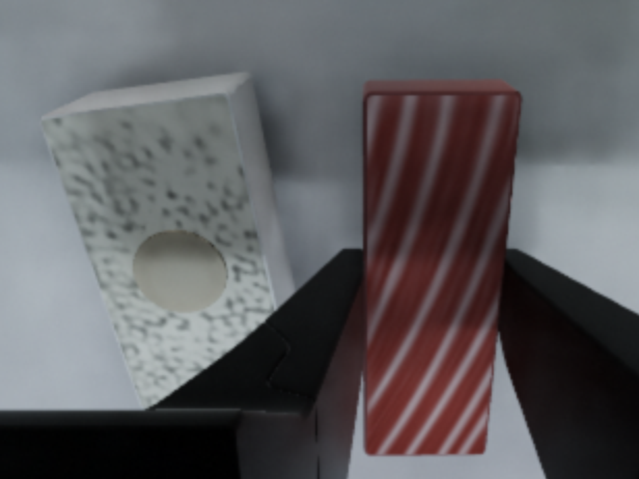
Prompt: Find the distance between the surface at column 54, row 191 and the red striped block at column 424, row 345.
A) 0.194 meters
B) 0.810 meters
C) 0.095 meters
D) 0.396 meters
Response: C

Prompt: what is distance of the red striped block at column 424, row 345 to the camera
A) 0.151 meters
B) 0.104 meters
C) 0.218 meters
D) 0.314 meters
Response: B

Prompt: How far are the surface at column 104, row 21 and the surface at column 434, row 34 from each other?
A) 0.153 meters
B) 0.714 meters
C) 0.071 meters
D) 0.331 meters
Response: C

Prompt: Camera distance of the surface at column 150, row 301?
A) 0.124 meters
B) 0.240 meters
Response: A

